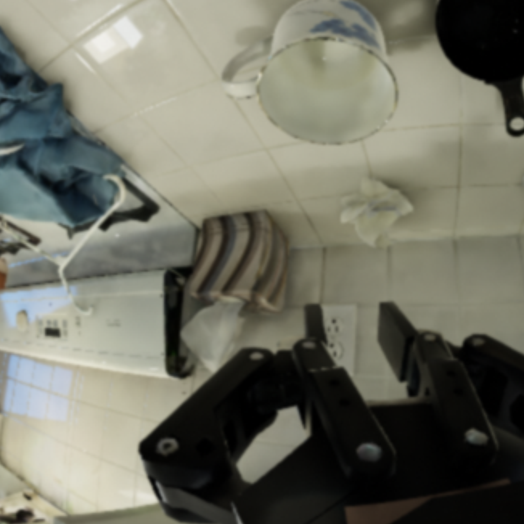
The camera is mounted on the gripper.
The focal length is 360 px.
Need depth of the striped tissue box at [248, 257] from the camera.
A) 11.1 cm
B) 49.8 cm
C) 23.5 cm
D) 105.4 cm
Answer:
B
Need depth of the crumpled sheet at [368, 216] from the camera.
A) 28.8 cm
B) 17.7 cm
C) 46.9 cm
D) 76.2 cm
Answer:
C
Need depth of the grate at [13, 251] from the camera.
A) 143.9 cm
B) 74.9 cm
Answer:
B
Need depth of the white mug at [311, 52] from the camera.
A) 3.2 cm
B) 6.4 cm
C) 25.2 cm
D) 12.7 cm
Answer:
C
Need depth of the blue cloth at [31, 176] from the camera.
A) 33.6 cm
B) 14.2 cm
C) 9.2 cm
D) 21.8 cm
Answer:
A
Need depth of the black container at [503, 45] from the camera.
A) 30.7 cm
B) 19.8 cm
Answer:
B
